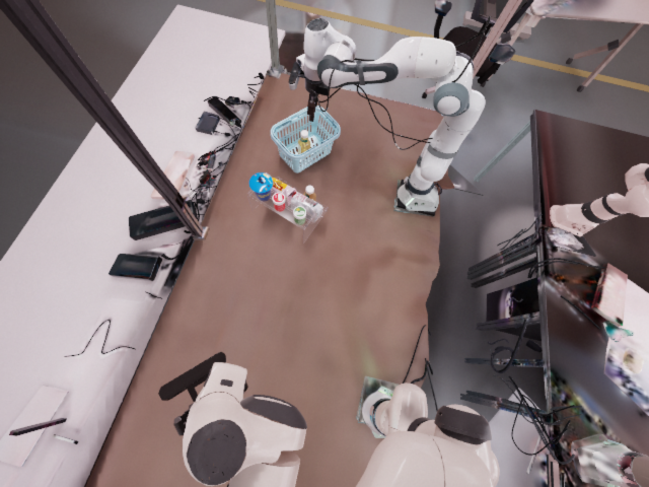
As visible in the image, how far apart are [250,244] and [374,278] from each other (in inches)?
24.40

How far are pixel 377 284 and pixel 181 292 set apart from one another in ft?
2.95

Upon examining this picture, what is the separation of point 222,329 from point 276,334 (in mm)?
232

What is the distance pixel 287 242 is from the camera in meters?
1.42

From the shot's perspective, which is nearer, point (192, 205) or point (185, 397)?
point (185, 397)

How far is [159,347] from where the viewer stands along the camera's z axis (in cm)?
120.4

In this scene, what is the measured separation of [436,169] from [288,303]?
0.85 metres

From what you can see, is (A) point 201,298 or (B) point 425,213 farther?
(B) point 425,213

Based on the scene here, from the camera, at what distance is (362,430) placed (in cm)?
115.6

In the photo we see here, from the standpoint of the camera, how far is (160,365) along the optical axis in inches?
46.48

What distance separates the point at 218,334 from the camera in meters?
1.24

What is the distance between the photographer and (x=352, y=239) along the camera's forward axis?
1.45 m

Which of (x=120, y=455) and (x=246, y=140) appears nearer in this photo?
(x=120, y=455)

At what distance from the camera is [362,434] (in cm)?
115.1

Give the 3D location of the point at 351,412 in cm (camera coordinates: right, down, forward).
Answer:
(10.9, 68.7, 117.6)

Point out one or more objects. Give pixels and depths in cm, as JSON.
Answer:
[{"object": "blue basket", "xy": [287, 122], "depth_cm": 146.6}, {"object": "dark rectangular box", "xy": [204, 123], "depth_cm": 162.2}]

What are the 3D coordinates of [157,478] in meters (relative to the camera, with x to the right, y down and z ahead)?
(-0.605, 0.852, 1.049)

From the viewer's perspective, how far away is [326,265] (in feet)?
4.57
